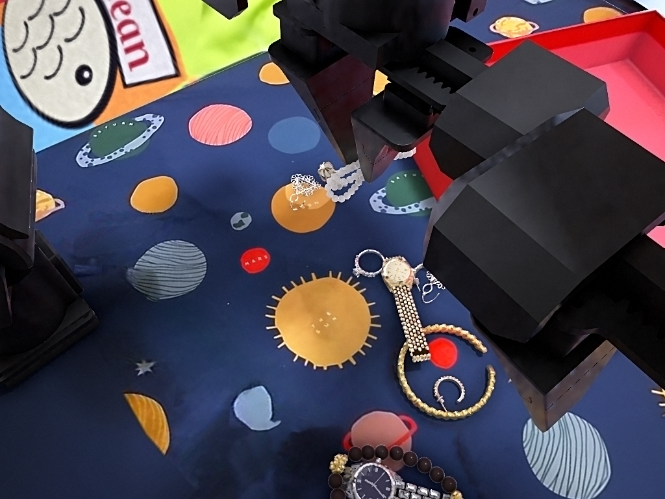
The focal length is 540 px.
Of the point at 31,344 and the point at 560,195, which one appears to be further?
the point at 31,344

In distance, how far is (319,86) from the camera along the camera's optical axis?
0.241 meters

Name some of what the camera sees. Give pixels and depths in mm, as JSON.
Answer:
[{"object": "gold bangle", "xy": [468, 412], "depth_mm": 313}, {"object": "gold wristwatch", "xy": [402, 271], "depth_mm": 360}, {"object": "white pearl necklace", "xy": [325, 169], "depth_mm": 288}, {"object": "silver filigree earring", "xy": [308, 180], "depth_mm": 411}, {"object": "dark bead bracelet", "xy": [369, 451], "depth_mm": 298}]

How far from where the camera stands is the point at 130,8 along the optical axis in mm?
474

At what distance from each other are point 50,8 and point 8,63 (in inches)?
2.40

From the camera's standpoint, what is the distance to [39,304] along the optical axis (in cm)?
30.0

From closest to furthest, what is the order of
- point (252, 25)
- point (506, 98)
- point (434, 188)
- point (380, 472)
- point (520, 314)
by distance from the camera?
1. point (520, 314)
2. point (506, 98)
3. point (380, 472)
4. point (434, 188)
5. point (252, 25)

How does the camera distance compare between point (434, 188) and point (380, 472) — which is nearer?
point (380, 472)

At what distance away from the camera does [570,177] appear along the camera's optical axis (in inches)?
5.08

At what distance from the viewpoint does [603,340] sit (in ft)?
0.457

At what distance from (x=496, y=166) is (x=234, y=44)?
42.3cm

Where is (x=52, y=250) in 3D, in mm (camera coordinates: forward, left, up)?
(305, 158, -1)

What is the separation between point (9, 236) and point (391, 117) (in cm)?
16.6

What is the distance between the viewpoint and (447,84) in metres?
0.209

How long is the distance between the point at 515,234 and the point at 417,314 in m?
0.224

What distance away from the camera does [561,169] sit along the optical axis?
0.130 m

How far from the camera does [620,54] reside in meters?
0.483

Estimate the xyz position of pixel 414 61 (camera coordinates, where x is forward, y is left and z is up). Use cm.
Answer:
(21.4, -3.3, 7.5)
